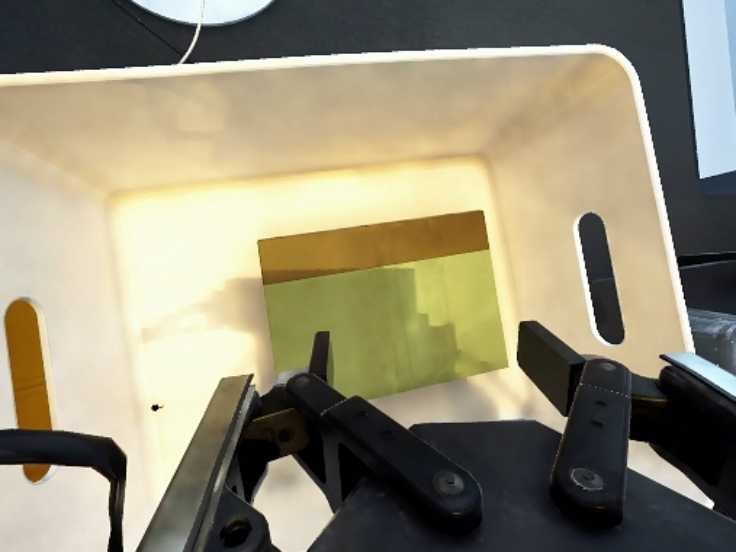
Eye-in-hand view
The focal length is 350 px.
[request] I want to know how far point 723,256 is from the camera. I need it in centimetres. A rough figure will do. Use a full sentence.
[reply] Point 723,256 sits 44 cm from the camera.
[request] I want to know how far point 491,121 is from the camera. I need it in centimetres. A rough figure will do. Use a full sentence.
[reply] Point 491,121 sits 29 cm from the camera.
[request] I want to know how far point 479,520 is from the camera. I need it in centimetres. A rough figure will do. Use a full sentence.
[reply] Point 479,520 sits 7 cm from the camera.
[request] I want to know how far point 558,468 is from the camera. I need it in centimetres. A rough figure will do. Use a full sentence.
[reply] Point 558,468 sits 7 cm from the camera.
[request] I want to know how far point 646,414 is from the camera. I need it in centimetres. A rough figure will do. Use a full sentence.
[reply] Point 646,414 sits 11 cm from the camera.
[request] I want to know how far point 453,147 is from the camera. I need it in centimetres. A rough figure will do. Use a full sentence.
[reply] Point 453,147 sits 33 cm from the camera.
